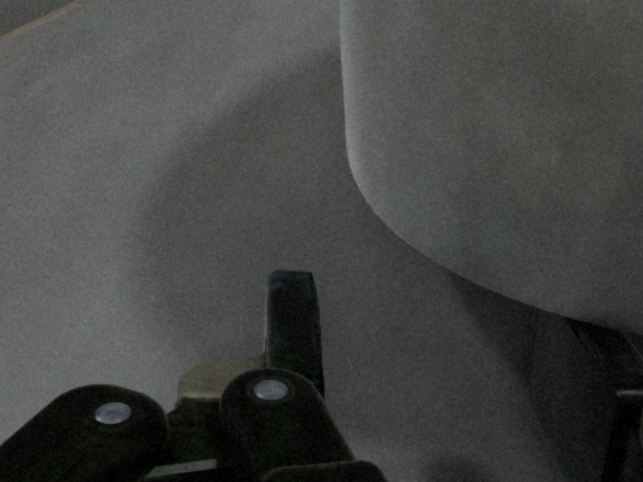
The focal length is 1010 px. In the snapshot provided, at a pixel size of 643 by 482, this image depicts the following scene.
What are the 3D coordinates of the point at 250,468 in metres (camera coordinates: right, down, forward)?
(-0.008, 0.024, 0.105)

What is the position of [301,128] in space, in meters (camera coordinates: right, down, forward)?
(-0.005, -0.028, 0.250)

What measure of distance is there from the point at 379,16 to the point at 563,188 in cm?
4.1

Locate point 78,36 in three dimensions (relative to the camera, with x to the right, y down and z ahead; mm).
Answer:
(-77, -65, 315)

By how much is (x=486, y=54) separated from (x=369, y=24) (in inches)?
1.13

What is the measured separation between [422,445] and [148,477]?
2.88 inches

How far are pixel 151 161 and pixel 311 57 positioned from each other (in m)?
0.05

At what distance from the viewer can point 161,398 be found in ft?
0.64

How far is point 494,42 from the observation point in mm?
138

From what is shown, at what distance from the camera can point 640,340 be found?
18.0cm

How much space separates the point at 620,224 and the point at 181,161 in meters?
0.14

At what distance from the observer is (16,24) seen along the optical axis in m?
1.18

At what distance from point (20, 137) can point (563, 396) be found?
0.18 m

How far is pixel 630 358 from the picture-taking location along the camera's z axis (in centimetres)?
13.9

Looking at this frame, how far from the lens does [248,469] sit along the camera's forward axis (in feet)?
0.35

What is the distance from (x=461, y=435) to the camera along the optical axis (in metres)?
0.17

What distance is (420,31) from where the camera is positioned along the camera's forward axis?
0.15 meters

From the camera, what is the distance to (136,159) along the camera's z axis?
258 mm
